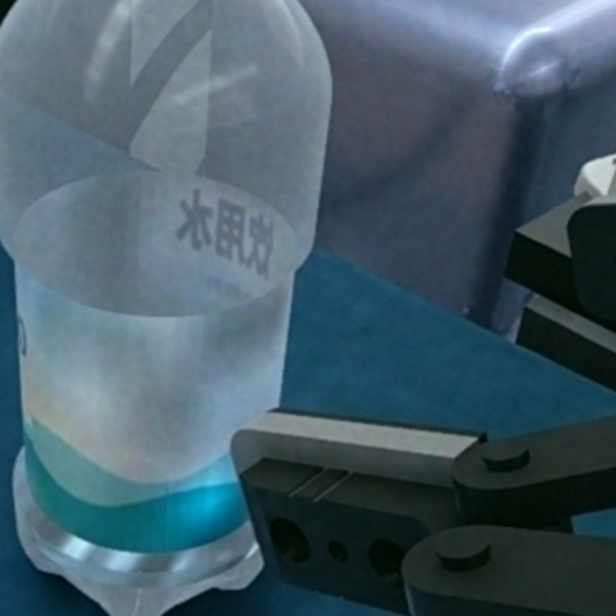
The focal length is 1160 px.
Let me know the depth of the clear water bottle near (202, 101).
18.4cm
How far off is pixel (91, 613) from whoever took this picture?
26.2cm
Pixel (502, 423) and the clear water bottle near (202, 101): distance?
18.2cm
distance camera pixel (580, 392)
35.4cm
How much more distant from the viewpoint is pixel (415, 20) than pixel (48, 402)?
32.2cm
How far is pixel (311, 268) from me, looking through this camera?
39.7cm
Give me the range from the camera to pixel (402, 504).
13.1cm
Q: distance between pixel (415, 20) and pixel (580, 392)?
25.1cm
